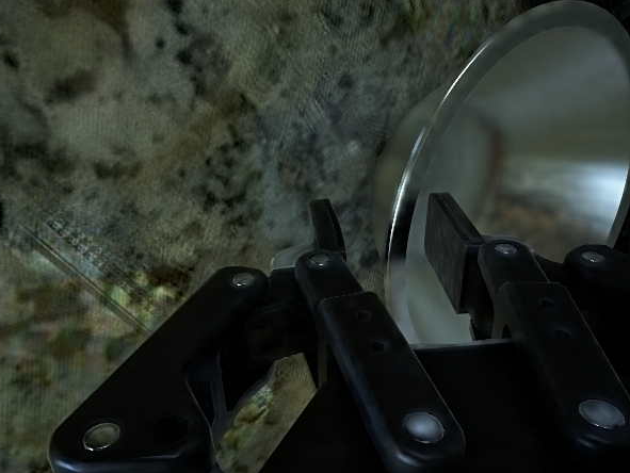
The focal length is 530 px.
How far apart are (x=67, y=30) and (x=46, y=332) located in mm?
83

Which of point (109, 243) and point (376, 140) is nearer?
point (109, 243)

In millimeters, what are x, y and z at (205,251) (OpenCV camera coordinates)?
(-36, 5, 174)

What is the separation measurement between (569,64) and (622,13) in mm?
50

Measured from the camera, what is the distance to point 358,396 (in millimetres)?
83

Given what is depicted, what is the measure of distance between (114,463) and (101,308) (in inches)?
3.60

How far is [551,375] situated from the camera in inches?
3.27

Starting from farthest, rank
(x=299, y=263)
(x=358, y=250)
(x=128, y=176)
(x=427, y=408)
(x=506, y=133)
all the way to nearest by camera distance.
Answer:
1. (x=506, y=133)
2. (x=358, y=250)
3. (x=128, y=176)
4. (x=299, y=263)
5. (x=427, y=408)

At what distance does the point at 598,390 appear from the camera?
0.080 m

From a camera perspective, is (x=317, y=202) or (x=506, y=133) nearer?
(x=317, y=202)

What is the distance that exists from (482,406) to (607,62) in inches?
6.33

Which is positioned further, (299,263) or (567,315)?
(299,263)

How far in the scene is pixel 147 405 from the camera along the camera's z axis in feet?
0.280

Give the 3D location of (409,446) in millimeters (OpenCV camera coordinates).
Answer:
(13, 28, 71)

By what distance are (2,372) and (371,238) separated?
0.445 ft

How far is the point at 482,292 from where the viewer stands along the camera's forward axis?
0.430ft

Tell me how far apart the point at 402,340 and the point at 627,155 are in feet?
0.587

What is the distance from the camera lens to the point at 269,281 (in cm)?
12.0

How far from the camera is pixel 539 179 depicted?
0.240 meters

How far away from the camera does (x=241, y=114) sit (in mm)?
165

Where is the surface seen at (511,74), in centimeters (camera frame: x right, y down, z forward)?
(7.5, -6.2, 20.5)

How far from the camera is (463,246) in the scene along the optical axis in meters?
0.138

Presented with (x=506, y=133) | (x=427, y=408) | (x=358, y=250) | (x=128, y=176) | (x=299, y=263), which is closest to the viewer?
(x=427, y=408)
